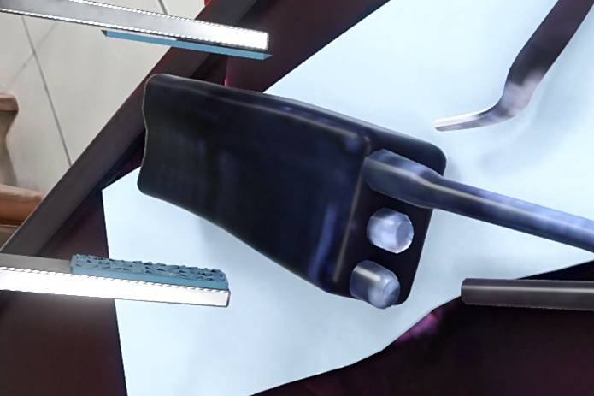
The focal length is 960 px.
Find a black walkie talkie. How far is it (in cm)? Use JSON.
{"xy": [309, 203], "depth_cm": 29.3}
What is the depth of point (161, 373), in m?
0.387
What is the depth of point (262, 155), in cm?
31.0
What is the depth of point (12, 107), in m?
2.222
